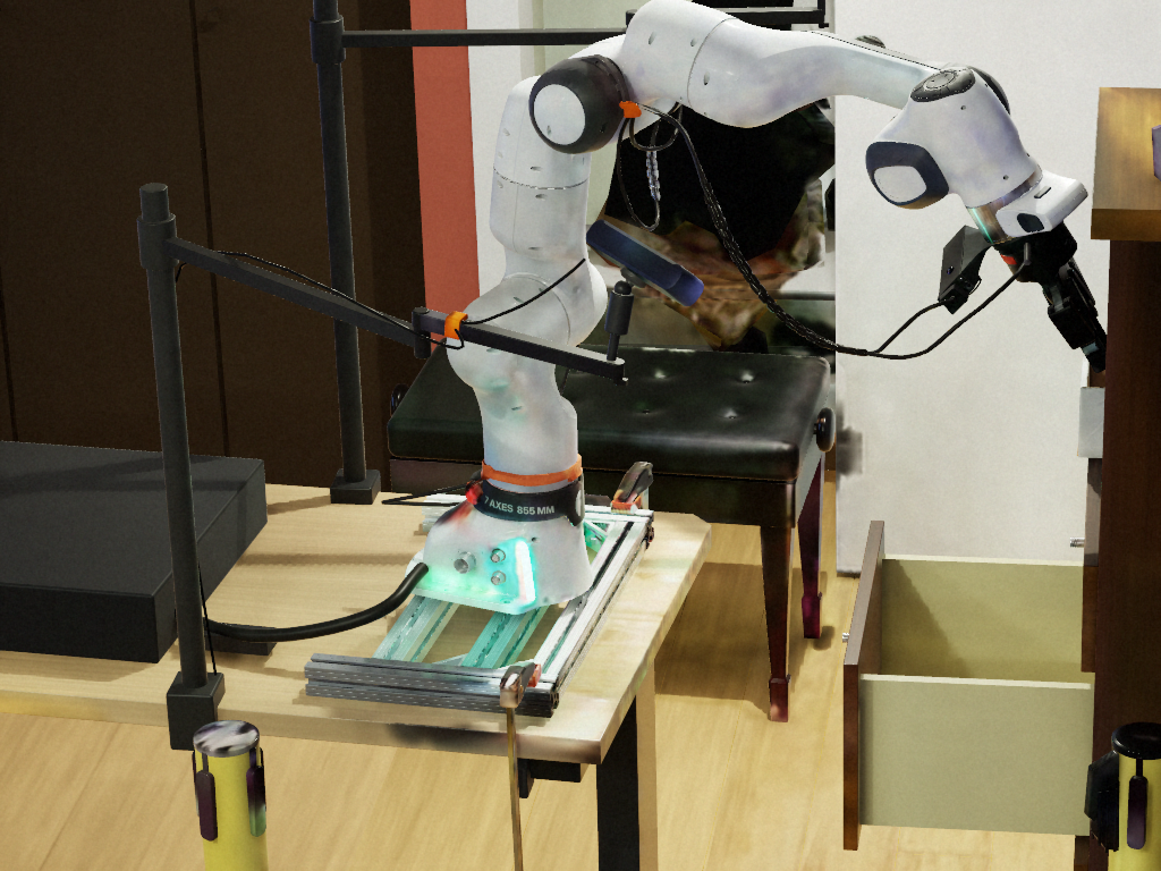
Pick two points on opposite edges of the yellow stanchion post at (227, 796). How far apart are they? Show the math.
Actual size ≈ 6.9 cm
Edges: (195, 798), (265, 794)
Size in the image = √((265 - 195)² + (798 - 794)²) = 70 px
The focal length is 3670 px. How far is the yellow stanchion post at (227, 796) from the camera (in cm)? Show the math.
Depth = focal length × actual size / size in the image = 3670 × 6.9 / 70 = 361.8 cm
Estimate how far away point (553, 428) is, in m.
4.27
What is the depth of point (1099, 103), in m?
3.85
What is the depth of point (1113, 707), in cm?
378.6
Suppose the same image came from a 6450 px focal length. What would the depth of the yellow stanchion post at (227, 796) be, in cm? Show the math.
Depth = focal length × actual size / size in the image = 6450 × 6.9 / 70 = 635.8 cm
